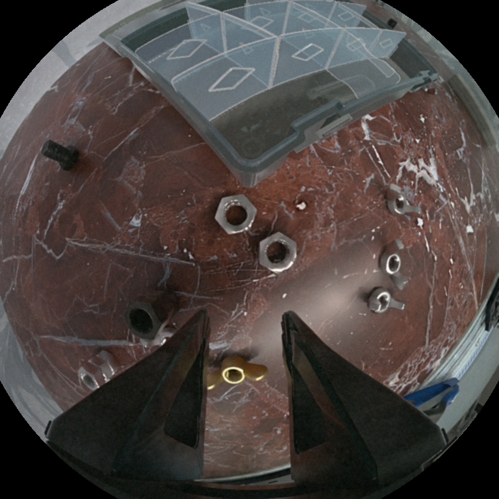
Q1. Hey, how wide's the silver nut at (281, 267)? Measure in cm. Roughly is fine. Format: JSON
A1. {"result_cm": 3}

Q2. Which object has the greater depth, the dark nut at (157, 308) or the silver nut at (281, 267)? Format: JSON
A2. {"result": "silver nut"}

Q3. How far does the gray organizer container at (331, 60) lie from the point of view of this shot? Measure in cm. Roughly is fine. Format: JSON
A3. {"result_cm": 11}

